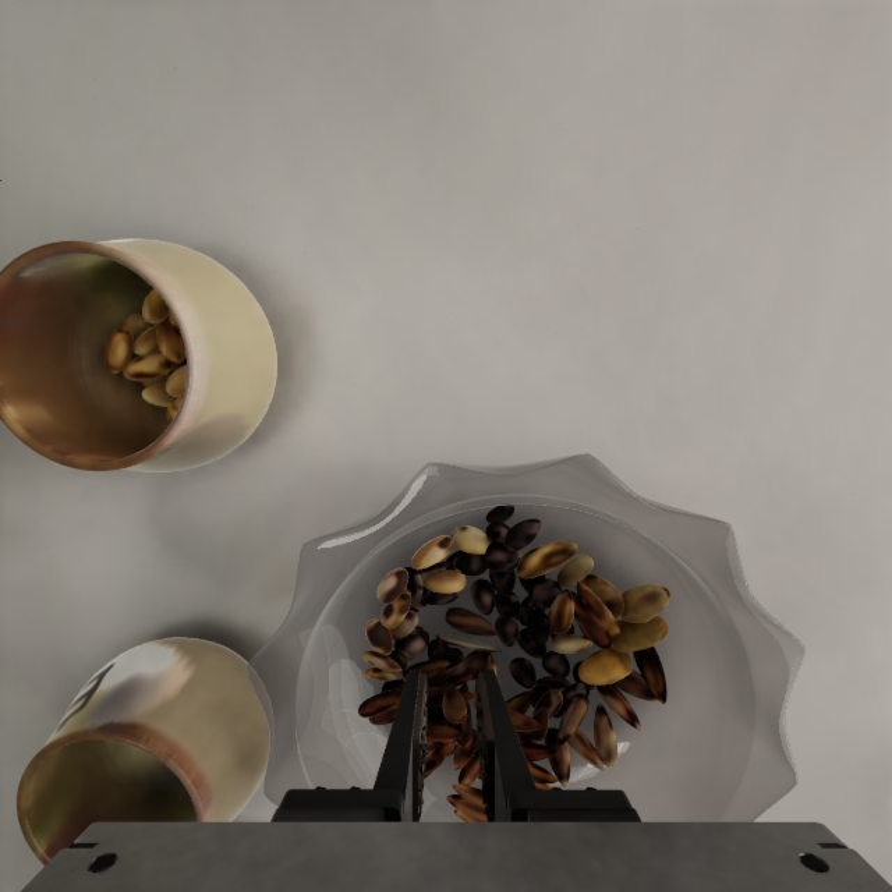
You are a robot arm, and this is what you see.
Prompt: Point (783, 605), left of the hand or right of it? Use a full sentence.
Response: Compared with the jaws, point (783, 605) is off to the right.

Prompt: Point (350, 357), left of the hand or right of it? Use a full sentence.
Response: Compared with the jaws, point (350, 357) is off to the left.

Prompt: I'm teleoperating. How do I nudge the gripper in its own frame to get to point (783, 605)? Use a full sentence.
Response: Move the gripper 13.9 cm right, 3.1 cm up and 2.1 cm forward.

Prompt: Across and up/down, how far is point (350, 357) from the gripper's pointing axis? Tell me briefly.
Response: Shift 4.0 cm left and 13.3 cm up.

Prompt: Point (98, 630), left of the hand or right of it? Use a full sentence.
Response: Compared with the jaws, point (98, 630) is off to the left.

